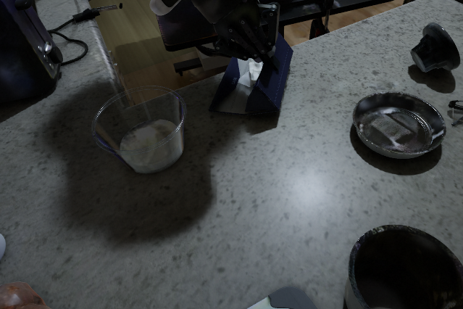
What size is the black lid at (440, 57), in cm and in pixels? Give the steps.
Real size: about 7.6 cm
Edges: (421, 38), (452, 69)
Size in pixels = sqrt((452 - 421)^2 + (69 - 38)^2) = 44 px
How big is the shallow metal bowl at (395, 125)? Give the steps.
Real size: about 13.3 cm
Edges: (354, 125), (445, 125)
Size in pixels = 445 - 354 = 91 px
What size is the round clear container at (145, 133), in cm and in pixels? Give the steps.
Real size: about 12.9 cm
Edges: (91, 125), (183, 132)
Size in pixels = sqrt((183 - 91)^2 + (132 - 125)^2) = 92 px
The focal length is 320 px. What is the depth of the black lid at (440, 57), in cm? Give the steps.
Depth = focal length * real size / size in pixels = 320 * 7.6 / 44 = 55.3 cm
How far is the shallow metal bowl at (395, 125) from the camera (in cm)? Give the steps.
Depth = focal length * real size / size in pixels = 320 * 13.3 / 91 = 46.8 cm
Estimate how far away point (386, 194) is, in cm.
43.5
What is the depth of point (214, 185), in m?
0.459
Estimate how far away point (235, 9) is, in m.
0.473
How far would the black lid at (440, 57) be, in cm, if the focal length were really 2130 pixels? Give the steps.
Depth = focal length * real size / size in pixels = 2130 * 7.6 / 44 = 367.9 cm
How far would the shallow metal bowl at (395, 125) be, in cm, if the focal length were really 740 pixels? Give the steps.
Depth = focal length * real size / size in pixels = 740 * 13.3 / 91 = 108.2 cm
